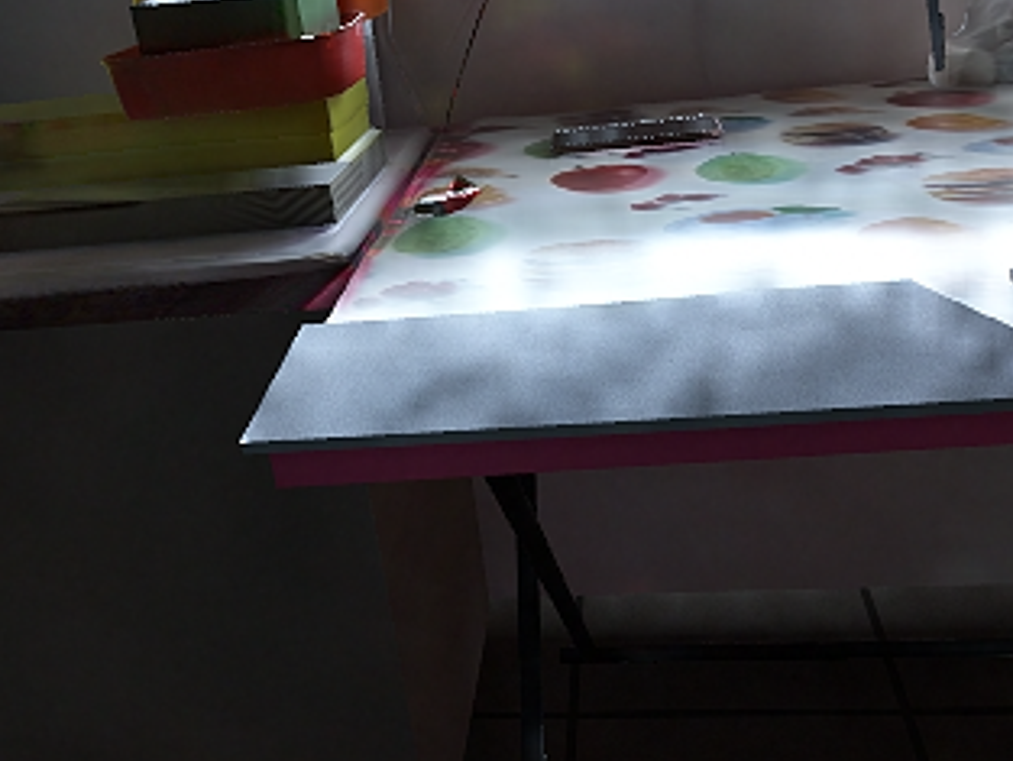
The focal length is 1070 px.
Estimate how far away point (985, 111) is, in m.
1.01
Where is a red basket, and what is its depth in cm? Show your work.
Location: (192, 92)
Edges: (115, 90), (365, 52)
Apparent span = √((365 − 115)² + (90 − 52)²) = 253 px
True span ≈ 22.6 cm
Distance from the camera = focal length × true span / apparent span = 1070 × 22.6 / 253 = 95.6 cm
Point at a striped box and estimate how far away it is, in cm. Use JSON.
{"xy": [312, 195], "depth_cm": 92.7}
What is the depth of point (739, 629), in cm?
146.1
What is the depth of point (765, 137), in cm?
102.5
